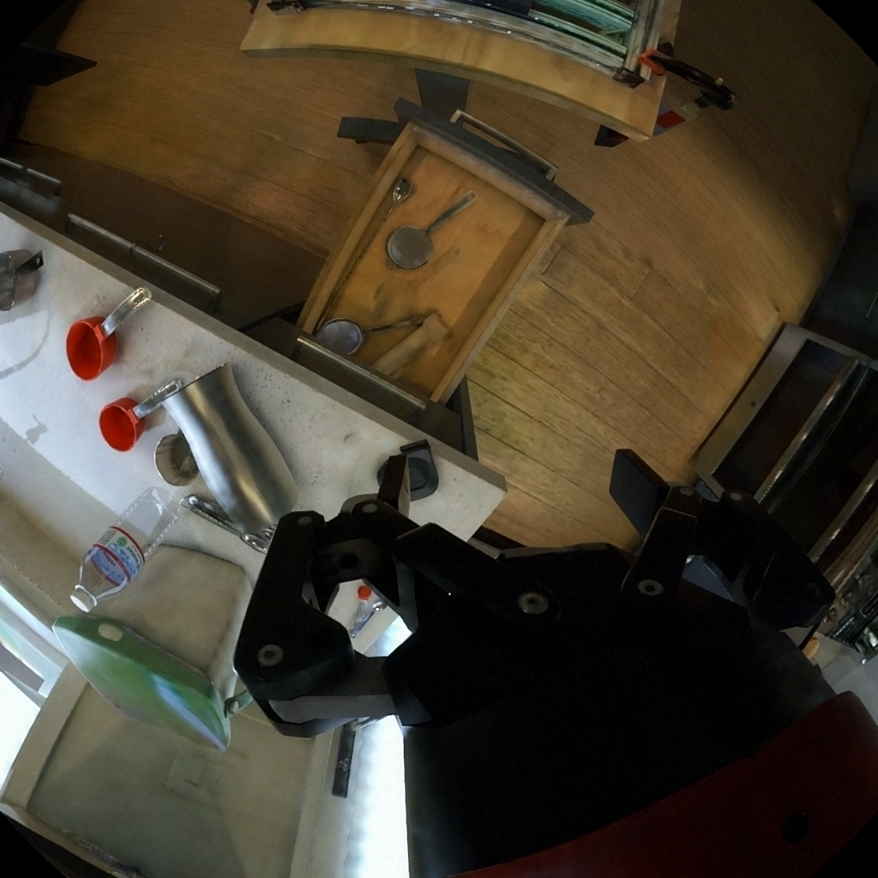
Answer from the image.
Operator: fingertips—point (466, 498) distance? Answer in a sentence.
Robot: The straight-line distance between the gripper tips and point (466, 498) is 271 mm.
Operator: In the gripper's own coordinates, how far up or down is point (181, 358) from its approach axis? Answer in a sentence.
Robot: The up/down offset of point (181, 358) from the tool axis, in the end effector's frame, is 18 mm up.
Operator: how much sideways and how much vertical for the gripper to target the silver metal container at (255, 473)
Answer in a sentence.
Robot: Lining the jaws up with the silver metal container at (255, 473) requires a translation of 202 mm left and 87 mm down.
Operator: How much approach distance remains between the fingertips and the silver metal container at (255, 473)? Answer in a sentence.
Robot: In the gripper's forward direction, the gap from the tips to the silver metal container at (255, 473) measures 155 mm.
